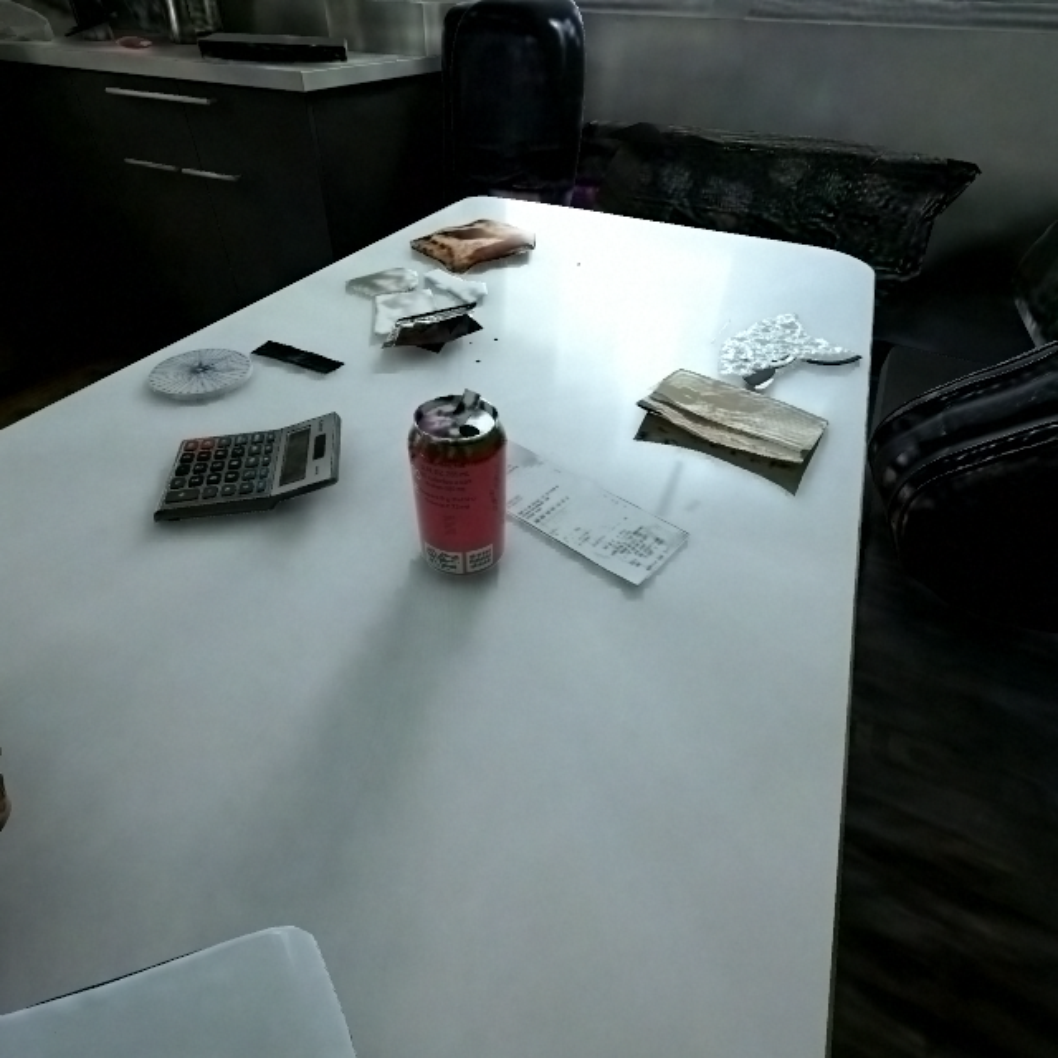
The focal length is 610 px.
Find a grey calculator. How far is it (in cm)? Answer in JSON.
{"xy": [290, 450], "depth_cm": 53.4}
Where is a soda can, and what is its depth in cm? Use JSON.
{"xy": [476, 465], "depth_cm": 38.2}
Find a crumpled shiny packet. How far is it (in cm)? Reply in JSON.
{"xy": [422, 326], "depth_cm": 71.3}
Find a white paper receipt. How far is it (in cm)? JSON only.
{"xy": [625, 536], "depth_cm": 49.0}
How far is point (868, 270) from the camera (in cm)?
97.3
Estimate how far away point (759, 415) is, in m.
0.62
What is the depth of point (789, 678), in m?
0.40
